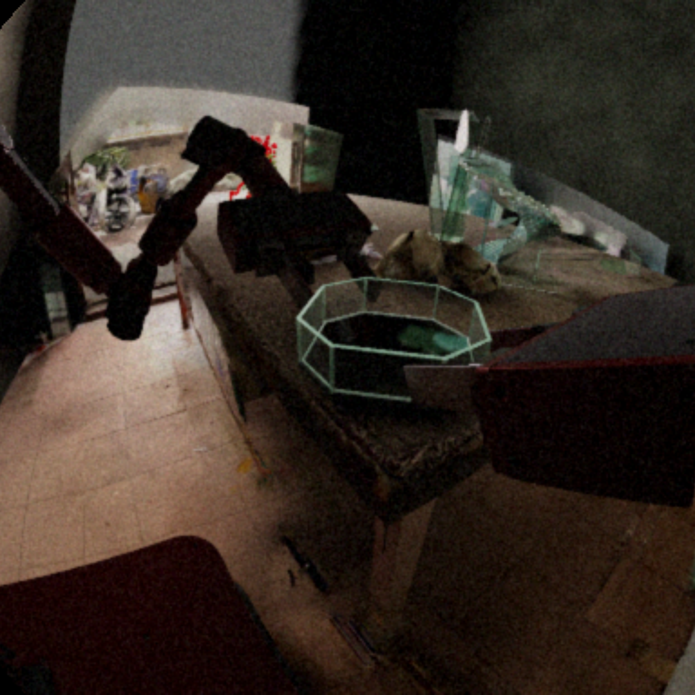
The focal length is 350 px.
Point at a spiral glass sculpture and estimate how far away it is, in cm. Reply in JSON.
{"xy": [511, 256], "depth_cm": 48.3}
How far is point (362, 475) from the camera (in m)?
0.191
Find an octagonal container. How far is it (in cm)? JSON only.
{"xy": [371, 357], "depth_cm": 21.0}
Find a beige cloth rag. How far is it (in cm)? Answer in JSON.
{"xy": [431, 259], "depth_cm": 43.8}
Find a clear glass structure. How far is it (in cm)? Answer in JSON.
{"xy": [428, 149], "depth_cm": 67.0}
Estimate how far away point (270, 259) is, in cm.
31.5
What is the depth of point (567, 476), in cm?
9.5
